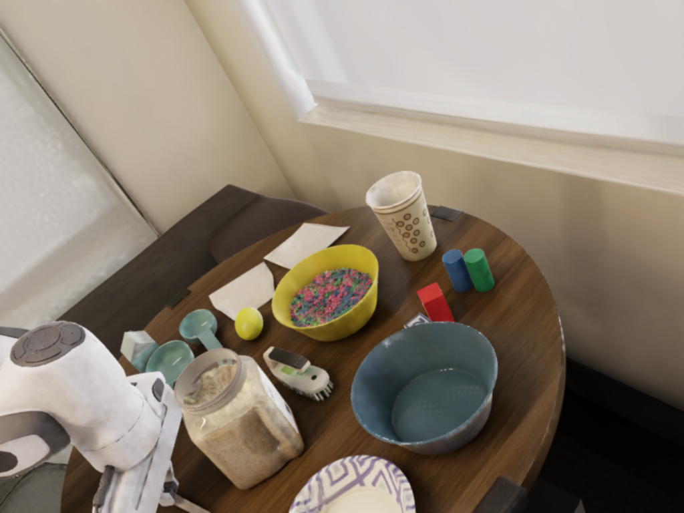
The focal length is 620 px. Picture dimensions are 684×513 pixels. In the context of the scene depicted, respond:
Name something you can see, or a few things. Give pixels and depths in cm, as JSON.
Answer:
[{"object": "yellow bowl", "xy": [353, 320], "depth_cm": 87.8}, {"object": "scrubbing brush", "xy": [291, 376], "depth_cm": 86.0}, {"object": "dark blue large bowl", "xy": [411, 390], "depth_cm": 79.0}, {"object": "paper cup", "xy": [413, 226], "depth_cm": 93.6}, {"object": "green block", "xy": [473, 267], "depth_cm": 84.4}, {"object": "napkin", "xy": [298, 242], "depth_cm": 116.6}]

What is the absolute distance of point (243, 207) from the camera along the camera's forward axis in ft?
6.822

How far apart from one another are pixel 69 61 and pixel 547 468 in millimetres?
1921

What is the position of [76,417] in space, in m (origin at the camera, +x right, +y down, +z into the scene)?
(-0.274, 0.166, 0.637)

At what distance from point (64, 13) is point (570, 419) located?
6.542ft

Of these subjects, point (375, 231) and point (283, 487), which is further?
point (375, 231)

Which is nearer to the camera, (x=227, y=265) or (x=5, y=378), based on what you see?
(x=5, y=378)

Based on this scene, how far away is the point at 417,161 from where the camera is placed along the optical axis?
1.705 metres

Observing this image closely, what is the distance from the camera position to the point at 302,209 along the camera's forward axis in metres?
1.873

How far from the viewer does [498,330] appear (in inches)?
31.82

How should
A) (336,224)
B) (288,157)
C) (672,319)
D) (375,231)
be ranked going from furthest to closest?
(288,157)
(672,319)
(336,224)
(375,231)

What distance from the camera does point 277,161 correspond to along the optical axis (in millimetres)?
2506

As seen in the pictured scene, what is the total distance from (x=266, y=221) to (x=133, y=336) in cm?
93.7

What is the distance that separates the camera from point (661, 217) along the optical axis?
1184 mm

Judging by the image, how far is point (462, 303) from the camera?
87.3cm

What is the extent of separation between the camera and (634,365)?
5.211ft

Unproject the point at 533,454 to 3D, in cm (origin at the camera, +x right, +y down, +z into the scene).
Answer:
(20.5, 21.2, 66.1)

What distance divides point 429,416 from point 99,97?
1.754 metres
